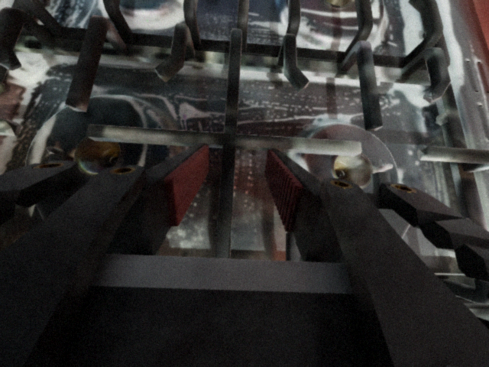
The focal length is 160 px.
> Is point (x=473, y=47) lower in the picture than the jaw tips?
No.
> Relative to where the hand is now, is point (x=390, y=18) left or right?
right
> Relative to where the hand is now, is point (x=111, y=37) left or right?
left
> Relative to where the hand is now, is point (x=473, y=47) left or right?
right
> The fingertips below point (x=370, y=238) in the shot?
No.
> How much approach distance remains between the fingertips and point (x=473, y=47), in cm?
12.1
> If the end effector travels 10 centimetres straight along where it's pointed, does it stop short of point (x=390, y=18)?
Yes.
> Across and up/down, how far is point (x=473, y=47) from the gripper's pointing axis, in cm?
right 29.0; up 11.0
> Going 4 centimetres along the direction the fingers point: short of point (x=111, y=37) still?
Yes.
